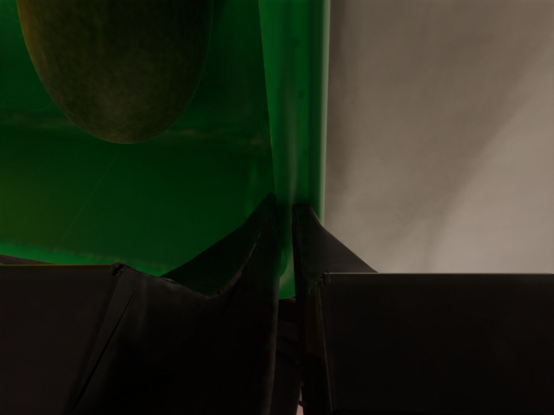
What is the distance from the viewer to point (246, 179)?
0.19m

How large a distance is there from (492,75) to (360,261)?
0.11 metres

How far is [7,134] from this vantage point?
0.22 m

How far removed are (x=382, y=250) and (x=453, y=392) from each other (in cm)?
21.8

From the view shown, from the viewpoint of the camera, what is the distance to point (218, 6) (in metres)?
0.15

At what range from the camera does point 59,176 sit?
0.20 meters

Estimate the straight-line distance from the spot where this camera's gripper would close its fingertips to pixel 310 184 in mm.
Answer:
23

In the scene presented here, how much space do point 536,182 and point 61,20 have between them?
7.17 inches

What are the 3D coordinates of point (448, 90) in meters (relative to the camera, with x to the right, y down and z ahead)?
(0.064, -0.043, 0.161)

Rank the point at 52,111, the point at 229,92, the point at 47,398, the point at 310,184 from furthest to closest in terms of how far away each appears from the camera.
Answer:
1. the point at 52,111
2. the point at 229,92
3. the point at 310,184
4. the point at 47,398

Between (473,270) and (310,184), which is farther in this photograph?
(473,270)

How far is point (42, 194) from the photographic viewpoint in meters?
0.20

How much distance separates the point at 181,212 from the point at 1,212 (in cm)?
8.3

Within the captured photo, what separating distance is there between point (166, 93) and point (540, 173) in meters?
0.15

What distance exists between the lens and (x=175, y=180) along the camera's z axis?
0.19m

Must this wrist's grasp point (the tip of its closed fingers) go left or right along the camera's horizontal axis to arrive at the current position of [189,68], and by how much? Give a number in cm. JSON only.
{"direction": "left", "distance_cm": 2.9}

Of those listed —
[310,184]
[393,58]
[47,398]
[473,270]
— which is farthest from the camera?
[473,270]

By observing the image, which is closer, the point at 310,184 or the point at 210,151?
the point at 310,184

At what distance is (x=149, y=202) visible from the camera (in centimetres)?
18.8

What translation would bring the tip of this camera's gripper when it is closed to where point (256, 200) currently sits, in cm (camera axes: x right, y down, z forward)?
(-1.1, 0.3, 4.0)

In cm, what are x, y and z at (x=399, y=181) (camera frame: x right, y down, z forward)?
(5.6, -1.2, 19.9)

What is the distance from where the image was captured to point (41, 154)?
0.21 m

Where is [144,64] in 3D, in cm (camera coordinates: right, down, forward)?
(-3.6, -3.9, 12.0)

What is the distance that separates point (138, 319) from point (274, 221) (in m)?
0.09

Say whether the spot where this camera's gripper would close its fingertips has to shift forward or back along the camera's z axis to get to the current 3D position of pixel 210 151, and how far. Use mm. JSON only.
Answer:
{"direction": "forward", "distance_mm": 57}

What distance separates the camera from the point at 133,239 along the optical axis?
0.591ft

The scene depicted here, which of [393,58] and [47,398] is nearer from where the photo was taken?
[47,398]
